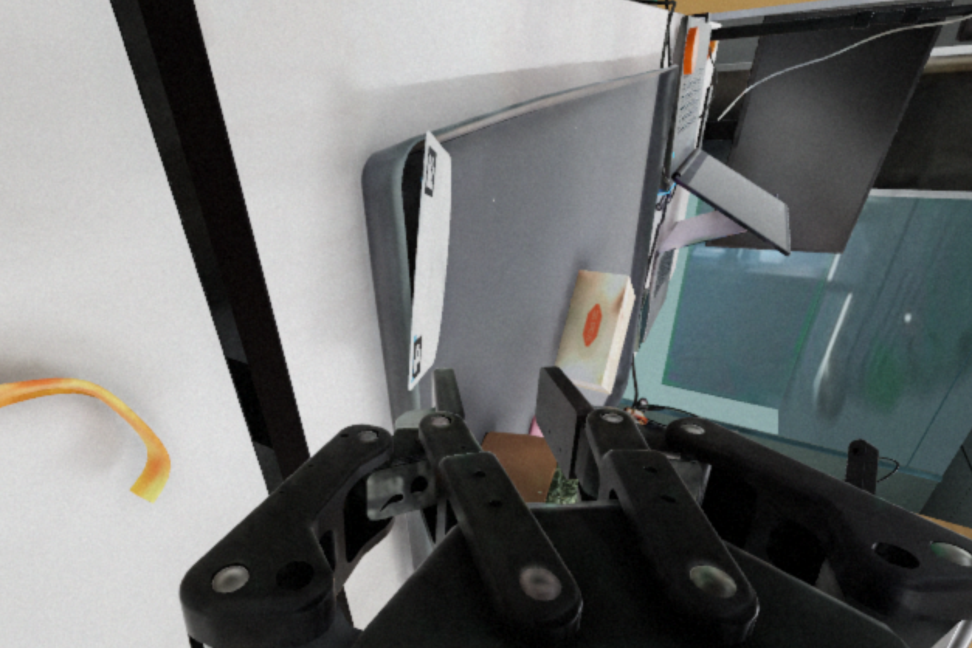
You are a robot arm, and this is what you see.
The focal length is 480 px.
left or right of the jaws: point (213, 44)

left

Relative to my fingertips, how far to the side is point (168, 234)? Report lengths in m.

left 0.112 m

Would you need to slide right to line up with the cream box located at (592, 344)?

yes

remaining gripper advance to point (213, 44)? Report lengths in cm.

3.1 cm

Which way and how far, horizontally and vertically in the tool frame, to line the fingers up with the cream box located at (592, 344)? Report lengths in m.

right 0.198 m, then down 0.123 m

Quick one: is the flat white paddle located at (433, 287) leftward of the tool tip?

yes

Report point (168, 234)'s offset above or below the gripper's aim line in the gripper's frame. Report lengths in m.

up 0.052 m

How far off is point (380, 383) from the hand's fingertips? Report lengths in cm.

12.1 cm

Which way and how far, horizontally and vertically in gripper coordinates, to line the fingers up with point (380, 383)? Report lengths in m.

left 0.044 m, then down 0.043 m

